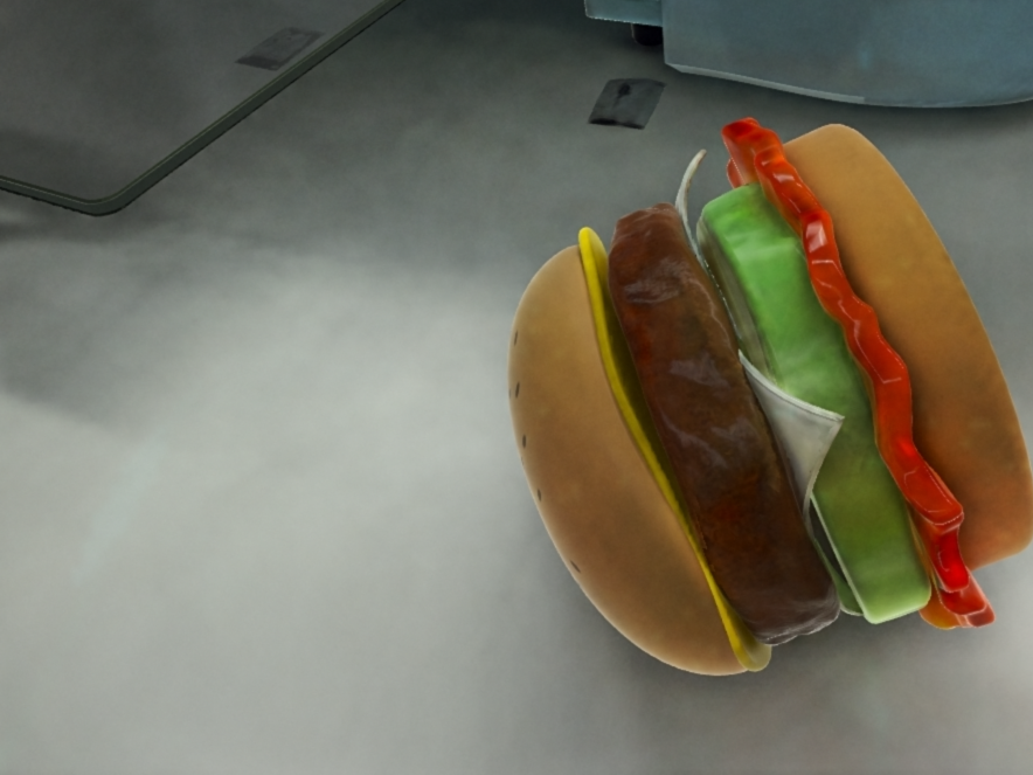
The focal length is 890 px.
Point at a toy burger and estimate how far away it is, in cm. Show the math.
Position in the image: (626, 452)
Edges: (535, 503), (982, 324)
Span in the image = sqrt((982 - 535)**2 + (503 - 324)**2) = 482 px
Real span ~ 5.9 cm
Distance from the camera = focal length * real span / span in the image = 890 * 5.9 / 482 = 10.9 cm
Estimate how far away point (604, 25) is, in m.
0.308
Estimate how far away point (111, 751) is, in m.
0.146
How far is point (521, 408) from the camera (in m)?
0.120
